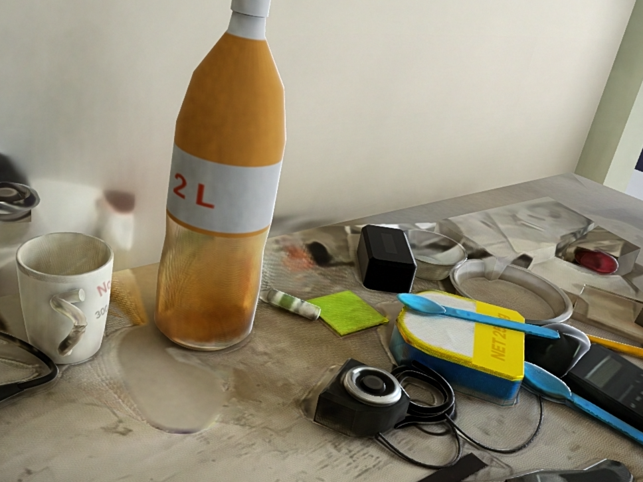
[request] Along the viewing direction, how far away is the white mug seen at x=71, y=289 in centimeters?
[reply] 57 centimeters
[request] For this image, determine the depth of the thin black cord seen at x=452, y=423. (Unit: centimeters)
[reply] 63 centimeters
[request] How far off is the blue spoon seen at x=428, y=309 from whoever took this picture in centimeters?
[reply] 74 centimeters
